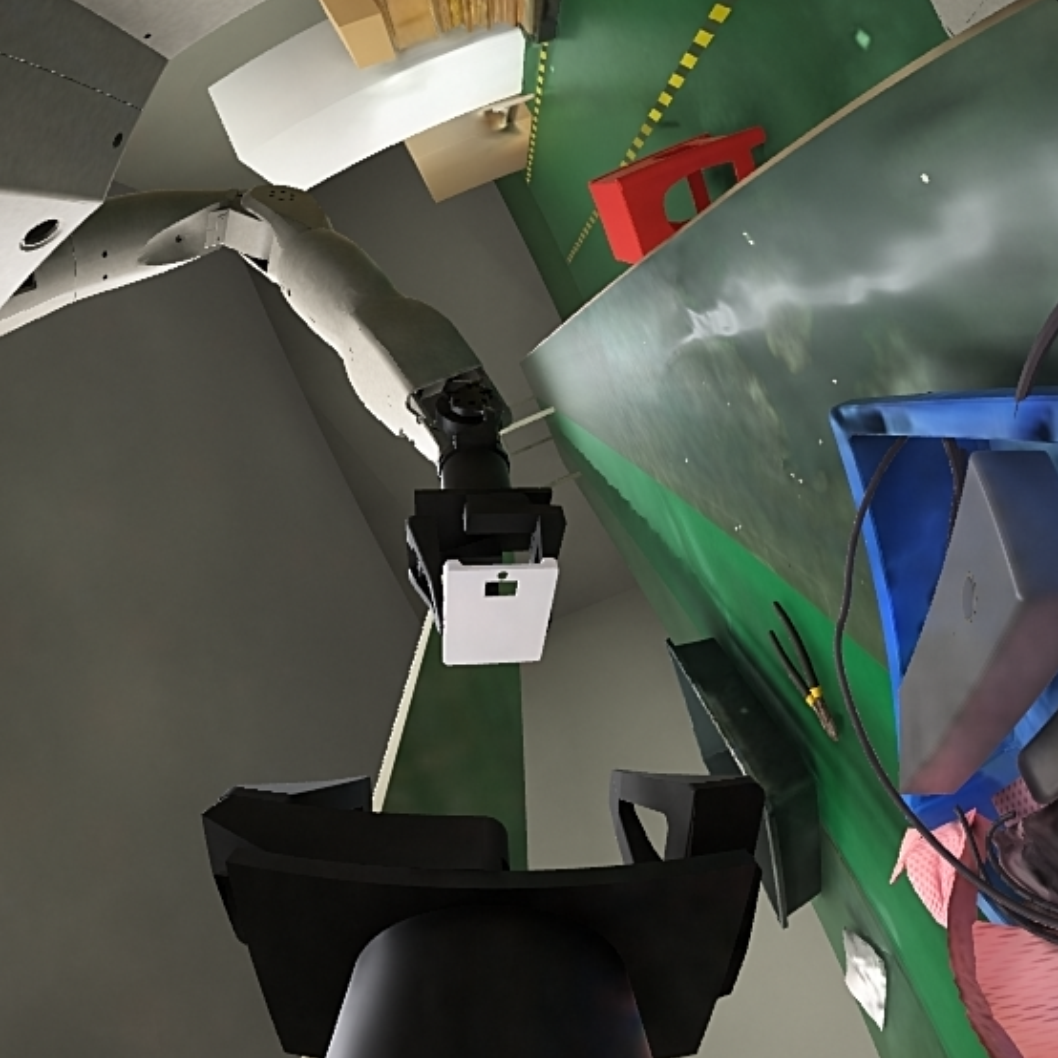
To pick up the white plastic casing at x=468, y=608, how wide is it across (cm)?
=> Approximately 6.8 cm.
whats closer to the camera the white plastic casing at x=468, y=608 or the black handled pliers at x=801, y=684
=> The white plastic casing.
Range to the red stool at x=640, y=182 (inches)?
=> Approximately 44.2 in.
